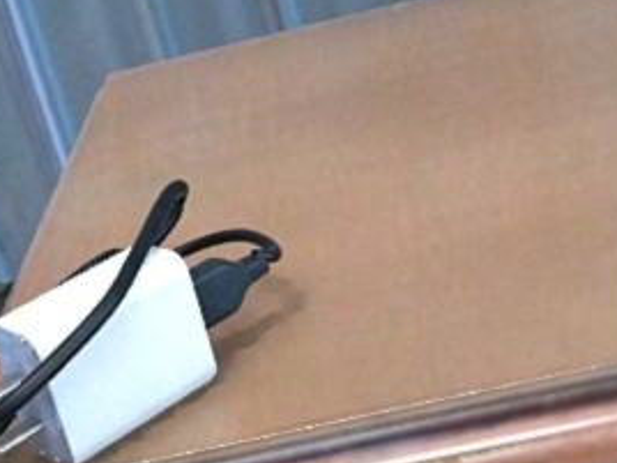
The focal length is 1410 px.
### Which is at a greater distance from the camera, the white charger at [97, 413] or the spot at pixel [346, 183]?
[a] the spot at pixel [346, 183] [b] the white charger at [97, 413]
a

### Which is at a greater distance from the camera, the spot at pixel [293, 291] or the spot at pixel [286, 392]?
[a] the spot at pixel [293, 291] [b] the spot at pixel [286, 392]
a

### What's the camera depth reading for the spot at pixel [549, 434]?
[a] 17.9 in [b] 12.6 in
b

